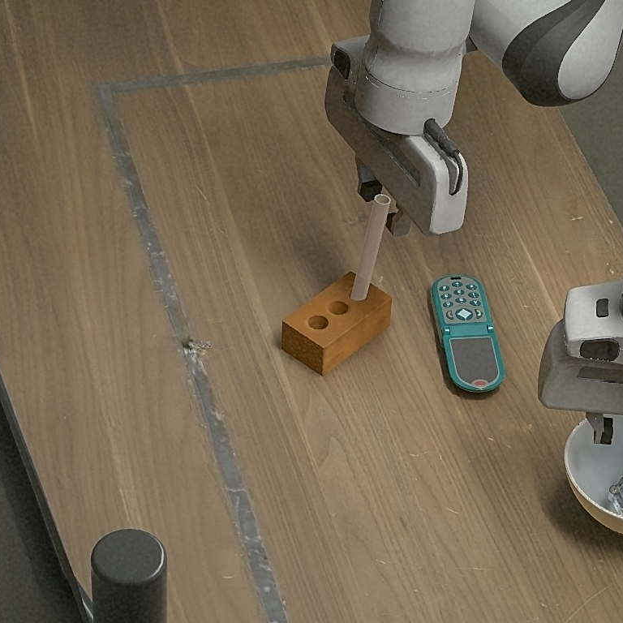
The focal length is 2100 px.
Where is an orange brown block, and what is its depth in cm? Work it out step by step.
Pixel: (304, 329)
Edges: (292, 356), (380, 289)
Apparent span = sqrt((380 - 292)^2 + (356 - 289)^2) = 111 px
True span ≈ 10.8 cm
Distance = focal length * true span / apparent span = 2100 * 10.8 / 111 = 204.3 cm
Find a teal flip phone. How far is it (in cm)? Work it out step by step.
Pixel: (479, 339)
Edges: (439, 340), (493, 326)
Apparent span = sqrt((493 - 439)^2 + (340 - 326)^2) = 56 px
True span ≈ 5.4 cm
Distance = focal length * true span / apparent span = 2100 * 5.4 / 56 = 202.5 cm
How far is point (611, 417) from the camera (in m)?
1.877
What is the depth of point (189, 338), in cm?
201.2
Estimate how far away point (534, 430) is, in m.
1.942
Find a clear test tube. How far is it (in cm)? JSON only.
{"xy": [358, 294], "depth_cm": 200.5}
